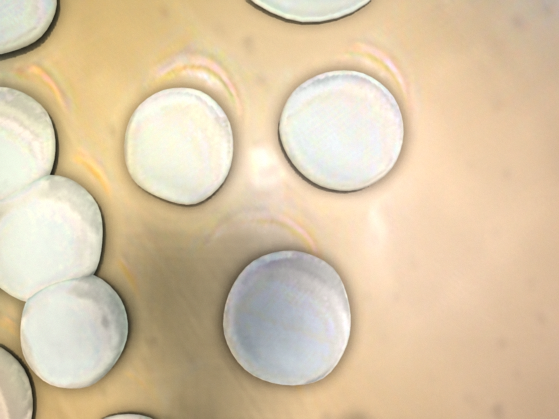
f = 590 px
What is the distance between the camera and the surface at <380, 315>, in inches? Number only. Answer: 5.2
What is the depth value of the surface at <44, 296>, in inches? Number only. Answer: 5.0
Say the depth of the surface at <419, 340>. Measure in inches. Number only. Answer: 5.2
